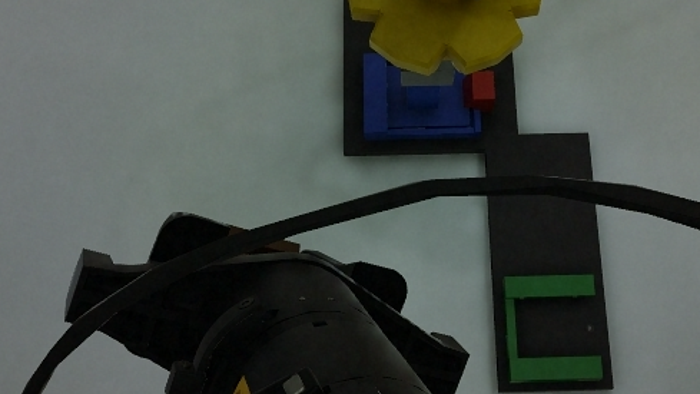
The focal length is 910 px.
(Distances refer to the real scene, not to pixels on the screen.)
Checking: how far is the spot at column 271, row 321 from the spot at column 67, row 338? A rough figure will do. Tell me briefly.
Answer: 6 centimeters or so.
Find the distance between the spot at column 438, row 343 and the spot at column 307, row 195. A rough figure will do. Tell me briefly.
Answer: roughly 26 centimeters
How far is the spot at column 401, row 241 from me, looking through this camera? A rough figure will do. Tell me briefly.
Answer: 57 centimeters or so.
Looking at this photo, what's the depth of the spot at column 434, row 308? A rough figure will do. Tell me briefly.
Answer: Close to 56 centimeters.
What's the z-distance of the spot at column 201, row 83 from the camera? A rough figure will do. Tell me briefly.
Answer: About 62 centimeters from the camera.
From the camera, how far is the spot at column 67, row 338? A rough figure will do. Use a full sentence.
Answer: The camera is 25 centimeters from the spot at column 67, row 338.
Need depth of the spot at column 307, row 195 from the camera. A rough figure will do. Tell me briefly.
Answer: The spot at column 307, row 195 sits about 59 centimeters away.
